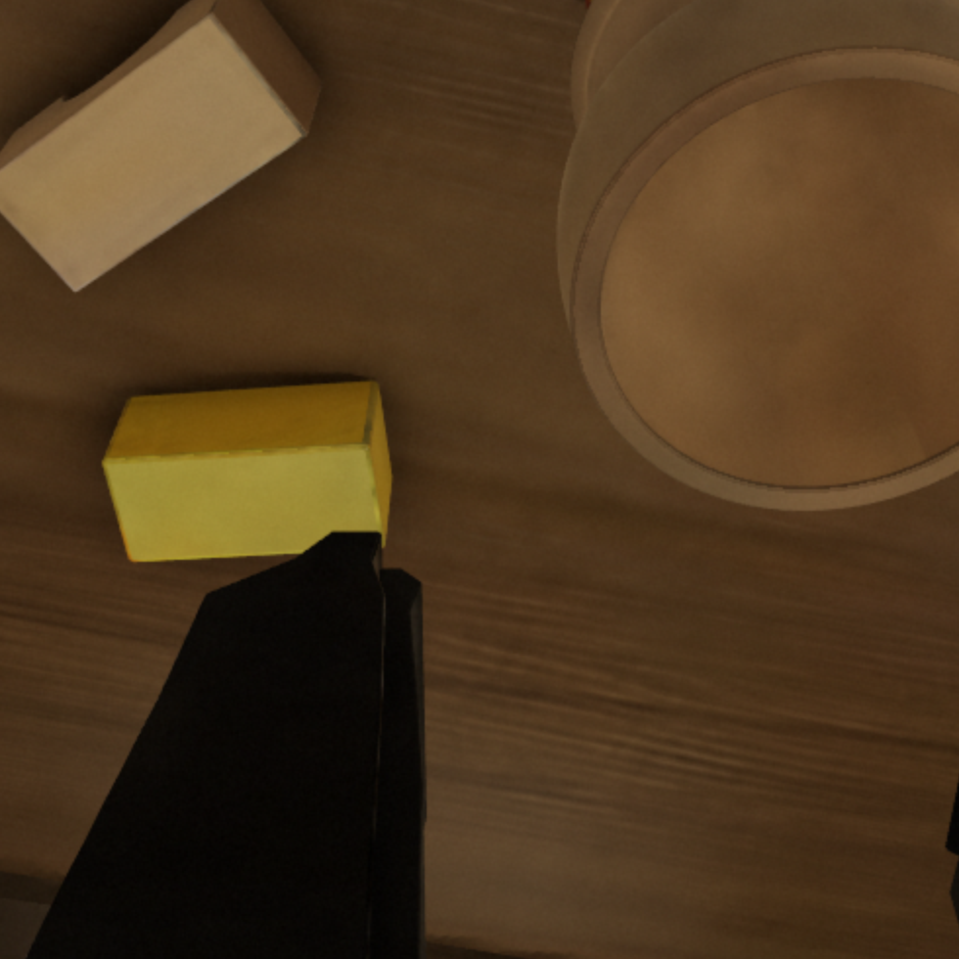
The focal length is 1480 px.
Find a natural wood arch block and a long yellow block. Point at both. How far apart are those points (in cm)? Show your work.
Natural wood arch block: pixel (241, 79), depth ~ 27.8 cm
Long yellow block: pixel (237, 470), depth ~ 32.9 cm
Difference in the image plane ~ 7.6 cm
Depth difference = 32.9 - 27.8 = 5.1 cm
Straight-line distance = sqrt(difference in the image plane**2 + depth difference**2) = sqrt(7.6**2 + 5.1**2) = 9.2 cm
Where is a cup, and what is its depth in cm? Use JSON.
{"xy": [770, 118], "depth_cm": 15.9}
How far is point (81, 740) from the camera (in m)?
0.418
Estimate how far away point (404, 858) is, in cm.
6.9
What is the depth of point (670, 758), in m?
0.415
